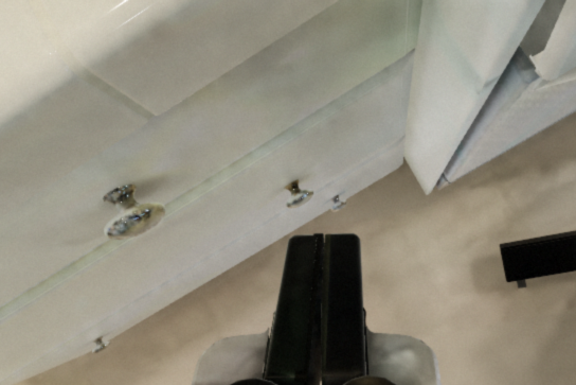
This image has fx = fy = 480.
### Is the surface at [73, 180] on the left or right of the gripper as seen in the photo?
Left.

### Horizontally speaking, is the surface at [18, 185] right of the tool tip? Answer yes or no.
No.

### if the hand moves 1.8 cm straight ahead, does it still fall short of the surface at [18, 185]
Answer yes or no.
Yes.

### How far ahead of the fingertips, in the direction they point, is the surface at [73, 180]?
Around 0.095 m.

